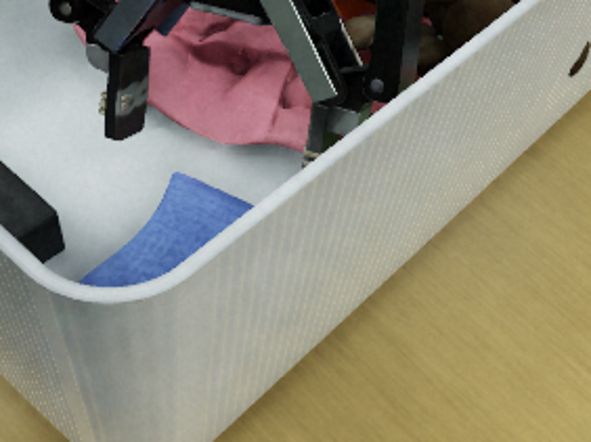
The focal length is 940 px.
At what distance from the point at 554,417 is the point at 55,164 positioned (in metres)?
0.255

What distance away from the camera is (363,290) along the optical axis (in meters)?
0.405

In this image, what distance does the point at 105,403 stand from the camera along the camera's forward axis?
0.969 ft

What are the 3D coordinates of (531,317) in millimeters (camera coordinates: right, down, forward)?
(109, 44, 425)

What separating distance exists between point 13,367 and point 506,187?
249mm

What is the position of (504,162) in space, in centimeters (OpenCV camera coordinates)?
(10.3, -2.9, 45.8)

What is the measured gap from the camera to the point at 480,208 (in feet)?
1.510

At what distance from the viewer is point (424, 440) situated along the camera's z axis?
0.386m

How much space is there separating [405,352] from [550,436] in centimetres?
7.1

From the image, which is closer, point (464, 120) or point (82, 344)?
point (82, 344)

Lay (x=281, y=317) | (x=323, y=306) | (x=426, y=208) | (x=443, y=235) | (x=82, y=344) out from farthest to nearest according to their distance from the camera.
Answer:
(x=443, y=235) → (x=426, y=208) → (x=323, y=306) → (x=281, y=317) → (x=82, y=344)

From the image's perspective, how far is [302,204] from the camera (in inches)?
10.88

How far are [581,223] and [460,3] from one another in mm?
125

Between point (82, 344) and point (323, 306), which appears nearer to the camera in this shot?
point (82, 344)

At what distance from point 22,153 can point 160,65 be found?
0.251 ft

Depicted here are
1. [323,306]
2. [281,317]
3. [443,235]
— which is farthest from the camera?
[443,235]

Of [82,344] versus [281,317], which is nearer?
[82,344]

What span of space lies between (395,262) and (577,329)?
91 millimetres

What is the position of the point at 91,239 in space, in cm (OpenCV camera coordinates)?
(-9.0, 0.8, 42.7)

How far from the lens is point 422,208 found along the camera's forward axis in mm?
389

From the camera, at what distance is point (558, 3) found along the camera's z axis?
0.347m

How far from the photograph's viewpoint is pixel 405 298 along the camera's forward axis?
426mm

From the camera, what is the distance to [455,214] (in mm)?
448
